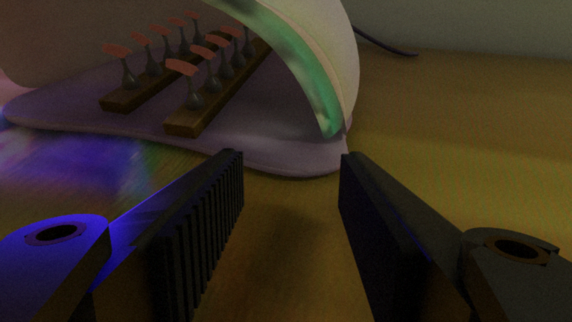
Which is more close to camera, the spot at pixel (x=440, y=255) or the nail tip stand @ (x=193, y=99)?
(A) the spot at pixel (x=440, y=255)
(B) the nail tip stand @ (x=193, y=99)
A
please estimate depth for the nail tip holder @ (x=113, y=99)
(A) 29.9 centimetres
(B) 16.9 centimetres
B
What's the as-the-crow-flies distance from the nail tip holder @ (x=113, y=99) to the spot at pixel (x=216, y=226)?
(A) 20.8 centimetres
(B) 5.8 centimetres
(C) 8.8 centimetres
(D) 13.5 centimetres
D
Depth of the spot at pixel (x=426, y=321) from the viewer?
(A) 8.3 centimetres
(B) 4.1 centimetres
(C) 16.6 centimetres
B
How much more distant from the viewpoint is the spot at pixel (x=216, y=226) than the spot at pixel (x=141, y=281)?
(A) 3.0 centimetres
(B) 1.8 centimetres
A
In this photo, does the spot at pixel (x=435, y=261) lie less than 1.8 centimetres from the point the shot was taken from?
(A) No
(B) Yes
A
